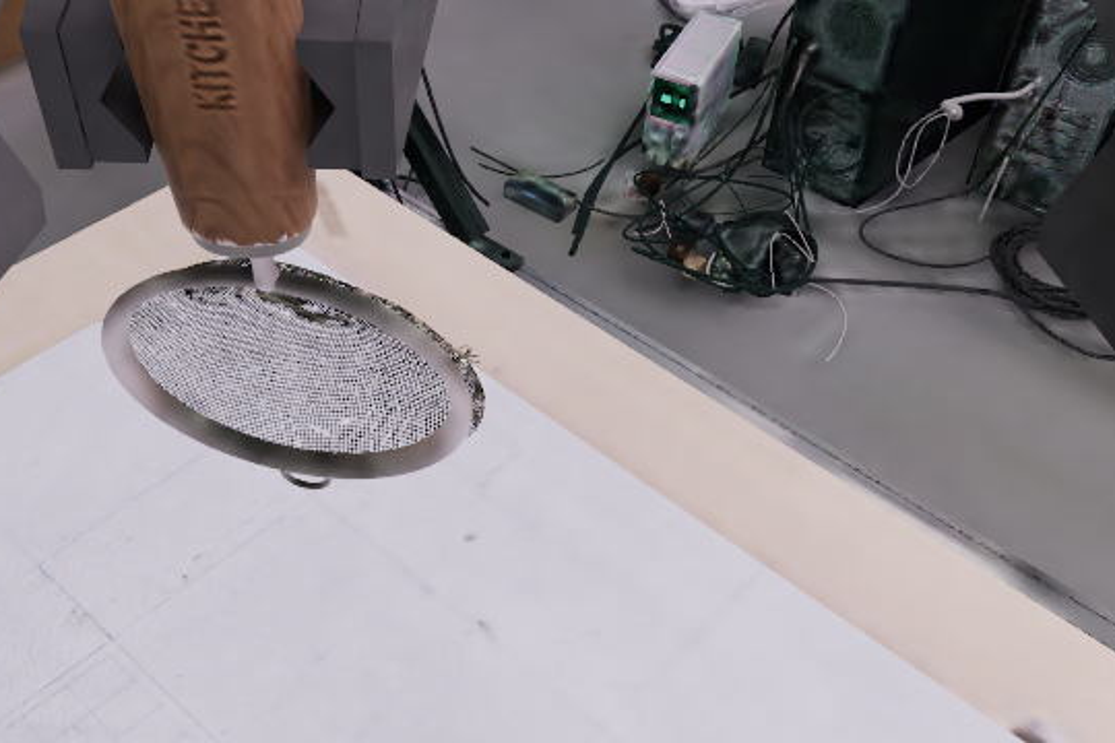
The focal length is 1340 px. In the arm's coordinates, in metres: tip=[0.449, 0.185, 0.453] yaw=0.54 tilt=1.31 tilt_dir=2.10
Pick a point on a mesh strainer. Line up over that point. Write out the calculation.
Mesh strainer: at (190, 85)
Spot straight below the gripper: below the picture
Gap right in the picture ≈ -0.042 m
Gap up in the picture ≈ 0.047 m
Picture right, in the arm's axes = (cos(yaw), sin(yaw)) = (cos(0.54), sin(0.54)) = (0.858, 0.514)
Picture up, in the arm's axes = (-sin(yaw), cos(yaw)) = (-0.514, 0.858)
Move = gap right · picture right + gap up · picture up = -0.042 · (0.858, 0.514) + 0.047 · (-0.514, 0.858) = (-0.060, 0.019) m
New position = tip + move = (0.449, 0.185) + (-0.060, 0.019) = (0.389, 0.204) m
Length of the move = √((-0.060)² + 0.019²) = 0.063 m
Lined up already (within 0.02 m)? 0.063 ≥ 0.02, so no
